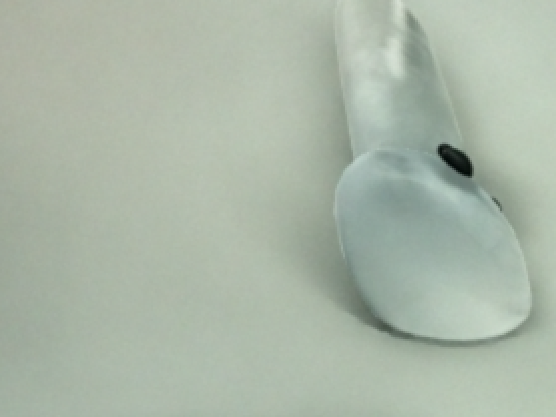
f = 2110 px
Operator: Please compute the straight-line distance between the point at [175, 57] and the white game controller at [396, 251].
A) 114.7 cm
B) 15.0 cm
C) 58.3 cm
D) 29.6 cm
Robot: B
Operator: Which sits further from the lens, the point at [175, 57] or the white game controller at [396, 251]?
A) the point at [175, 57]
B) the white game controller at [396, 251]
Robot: A
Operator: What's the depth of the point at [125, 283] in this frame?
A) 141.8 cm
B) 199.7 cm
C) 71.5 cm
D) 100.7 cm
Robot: C
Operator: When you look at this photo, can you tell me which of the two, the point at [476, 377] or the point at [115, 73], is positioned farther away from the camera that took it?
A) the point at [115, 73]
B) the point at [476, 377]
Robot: A
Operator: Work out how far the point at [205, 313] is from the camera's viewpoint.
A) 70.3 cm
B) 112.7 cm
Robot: A
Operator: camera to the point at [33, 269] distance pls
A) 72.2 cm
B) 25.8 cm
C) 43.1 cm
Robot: A
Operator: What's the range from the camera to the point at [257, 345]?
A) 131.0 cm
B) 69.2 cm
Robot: B
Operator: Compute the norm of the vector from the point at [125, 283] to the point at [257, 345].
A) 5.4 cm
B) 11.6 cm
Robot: A
